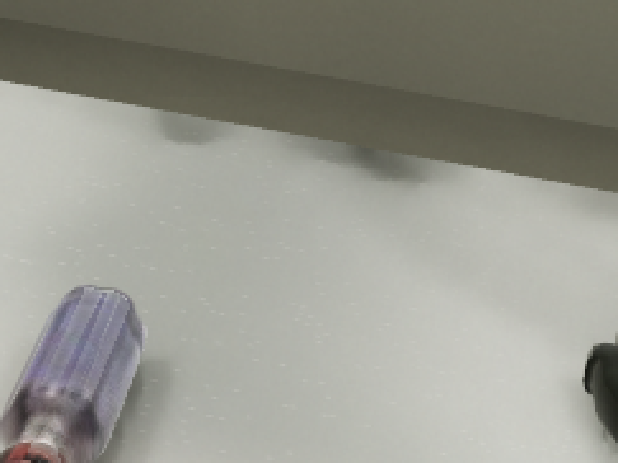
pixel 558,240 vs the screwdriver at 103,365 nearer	The screwdriver at 103,365.
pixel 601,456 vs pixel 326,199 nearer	Pixel 601,456.
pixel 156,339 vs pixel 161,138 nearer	Pixel 156,339.
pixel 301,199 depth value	24.1 in.
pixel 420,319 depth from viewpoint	21.9 in.
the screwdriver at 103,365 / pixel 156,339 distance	2.1 in.
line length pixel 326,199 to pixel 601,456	5.4 in.
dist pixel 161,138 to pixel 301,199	2.0 in.
